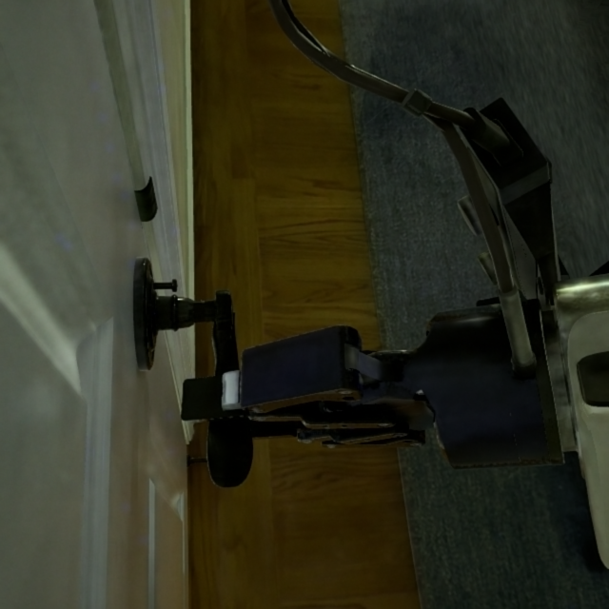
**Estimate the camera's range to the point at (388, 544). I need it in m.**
1.23m

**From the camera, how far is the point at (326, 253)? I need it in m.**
1.43m

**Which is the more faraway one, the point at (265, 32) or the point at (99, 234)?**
The point at (265, 32)

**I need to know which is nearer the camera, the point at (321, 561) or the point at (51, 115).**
The point at (51, 115)

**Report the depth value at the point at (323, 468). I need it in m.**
1.26m

